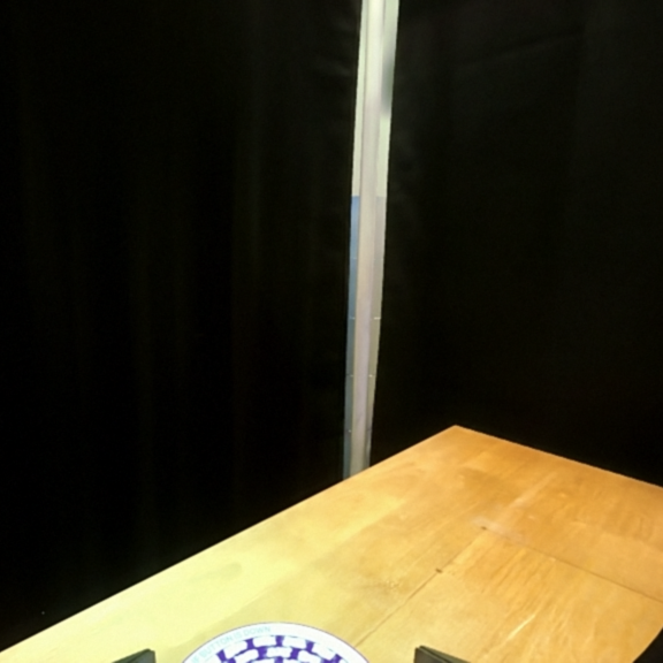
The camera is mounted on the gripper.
1. Project the fingertip-to-spot at column 363, row 515 vector onto the approach axis: how long is it? Give it in cm.
About 29.7cm, forward only.
2. Project the fingertip-to-spot at column 141, row 630 vector onto the approach axis: how long is it? Give it in cm.
About 15.4cm, forward only.
3. Project the fingertip-to-spot at column 551, row 584 vector onto the approach axis: how long is it? Give it in cm.
About 20.2cm, forward only.
4. Left of the end effector or right of it, where's the spot at column 551, row 584?
Hmm, right.
5. The spot at column 363, row 515 — left of the gripper or not? True or false?
False.
6. Is the spot at column 141, row 630 rightward of where the gripper currently is? True or false?
False.
